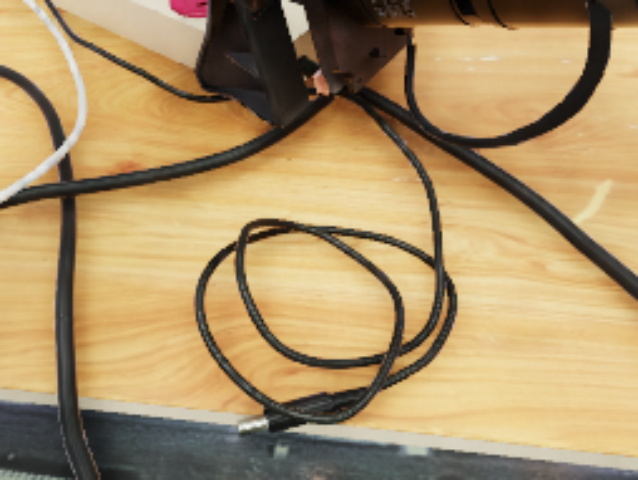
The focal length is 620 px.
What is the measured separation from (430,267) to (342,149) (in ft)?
0.257

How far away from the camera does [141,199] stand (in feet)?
0.913

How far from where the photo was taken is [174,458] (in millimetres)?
217

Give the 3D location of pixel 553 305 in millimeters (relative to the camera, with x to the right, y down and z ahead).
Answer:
(88, 25, 246)

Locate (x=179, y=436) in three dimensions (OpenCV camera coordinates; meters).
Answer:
(-0.052, 0.072, 0.222)

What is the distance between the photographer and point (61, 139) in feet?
0.963

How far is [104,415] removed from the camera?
226 millimetres

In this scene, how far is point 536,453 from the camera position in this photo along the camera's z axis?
0.709 ft

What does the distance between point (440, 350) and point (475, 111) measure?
0.140 metres

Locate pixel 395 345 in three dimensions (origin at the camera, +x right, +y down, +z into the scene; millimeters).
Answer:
(26, 37, 220)

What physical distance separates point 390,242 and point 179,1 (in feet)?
0.576

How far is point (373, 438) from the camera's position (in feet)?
0.723

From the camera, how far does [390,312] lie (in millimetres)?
242

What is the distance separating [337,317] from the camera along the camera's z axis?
24.0 cm

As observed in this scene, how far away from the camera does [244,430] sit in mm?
202

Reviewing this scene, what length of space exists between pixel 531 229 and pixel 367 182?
2.81 inches
